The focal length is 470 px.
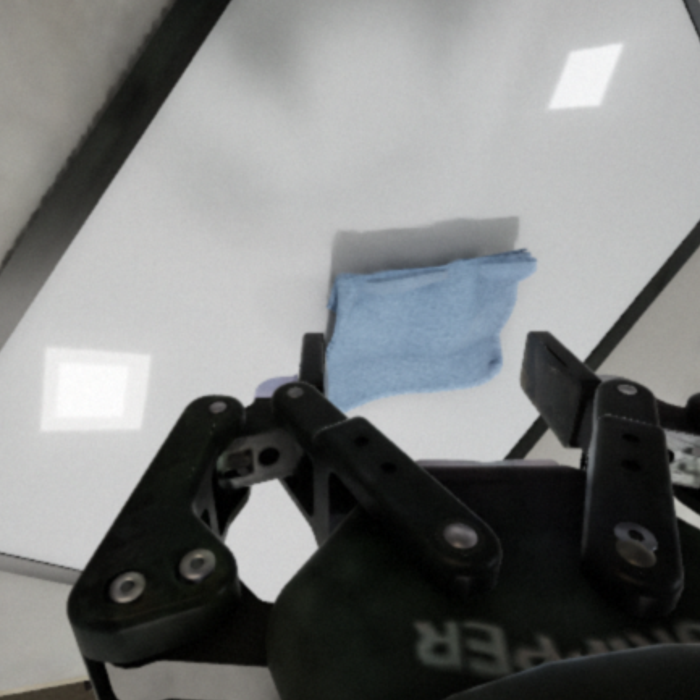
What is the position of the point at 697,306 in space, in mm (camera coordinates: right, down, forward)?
(352, -47, 501)

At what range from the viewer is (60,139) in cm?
22.7

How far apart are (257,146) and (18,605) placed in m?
0.356

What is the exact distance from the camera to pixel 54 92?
21.8 centimetres

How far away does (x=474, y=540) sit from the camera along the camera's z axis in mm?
72

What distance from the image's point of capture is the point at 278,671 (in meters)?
0.064

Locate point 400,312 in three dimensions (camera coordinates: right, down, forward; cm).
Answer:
(3.1, -2.5, 30.9)

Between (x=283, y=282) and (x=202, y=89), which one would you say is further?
(x=283, y=282)

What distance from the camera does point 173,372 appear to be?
11.42 inches

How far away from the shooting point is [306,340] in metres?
0.152

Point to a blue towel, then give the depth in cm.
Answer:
[392, 338], 32.9 cm

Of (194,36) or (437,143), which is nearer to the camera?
(194,36)

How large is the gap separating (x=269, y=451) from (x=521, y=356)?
33.5 cm

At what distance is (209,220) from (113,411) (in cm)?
13.2

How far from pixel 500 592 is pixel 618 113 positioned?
1.249ft

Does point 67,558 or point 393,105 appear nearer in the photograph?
point 393,105

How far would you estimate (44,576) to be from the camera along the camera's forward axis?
0.312 meters

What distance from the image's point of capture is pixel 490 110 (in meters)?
0.302
